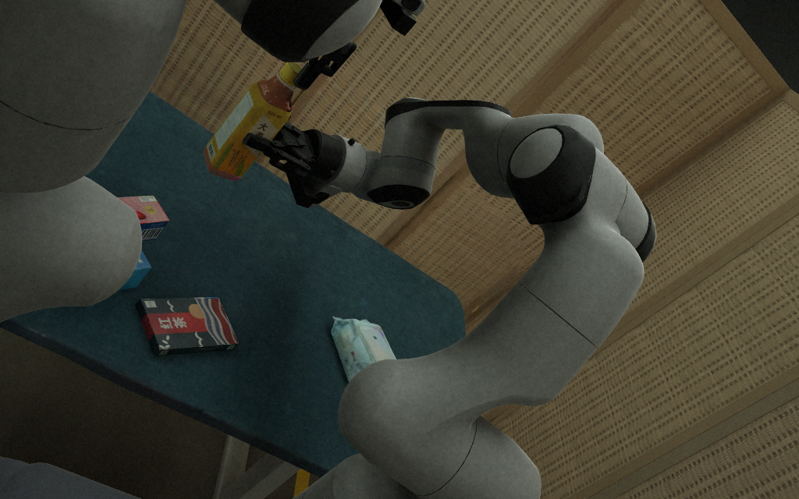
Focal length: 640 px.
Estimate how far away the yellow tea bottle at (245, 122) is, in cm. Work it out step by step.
Actual size ≈ 6.8 cm
Endpoints: (231, 111), (267, 139)
Size in the image = √((267 - 231)² + (139 - 111)²) = 46 px
Depth = focal length · actual size / size in the image = 640 · 6.8 / 46 = 94.6 cm
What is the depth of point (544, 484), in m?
1.669
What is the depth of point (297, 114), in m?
1.946
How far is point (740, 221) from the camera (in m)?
1.676
